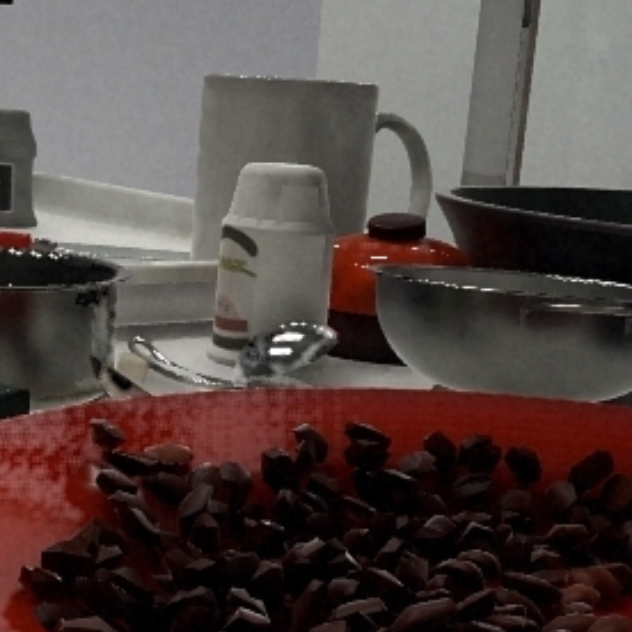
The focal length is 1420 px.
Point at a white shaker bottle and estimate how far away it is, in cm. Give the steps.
Pixel: (273, 234)
Edges: (220, 260), (331, 274)
Size in the image = sqrt((331 - 220)**2 + (274 - 260)**2) = 112 px
Real size ~ 3.9 cm
Distance from the camera = focal length * real size / size in the image = 1420 * 3.9 / 112 = 49.4 cm
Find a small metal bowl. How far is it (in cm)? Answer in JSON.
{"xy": [591, 360], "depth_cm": 39.3}
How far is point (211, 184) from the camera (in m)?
0.646
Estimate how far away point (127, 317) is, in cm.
55.6
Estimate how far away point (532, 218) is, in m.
0.482
